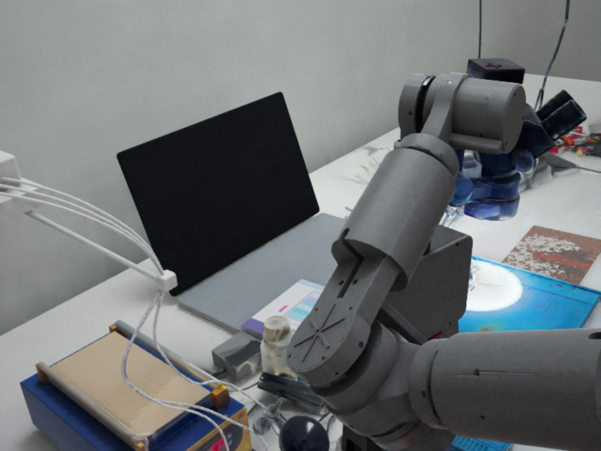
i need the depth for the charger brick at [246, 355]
1.08 m
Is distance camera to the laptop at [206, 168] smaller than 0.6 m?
No
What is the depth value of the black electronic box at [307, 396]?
1.00 m
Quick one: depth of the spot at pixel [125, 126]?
1.37 m
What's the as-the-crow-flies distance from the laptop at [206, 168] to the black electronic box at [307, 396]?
0.54 m
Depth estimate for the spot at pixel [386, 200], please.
0.57 m
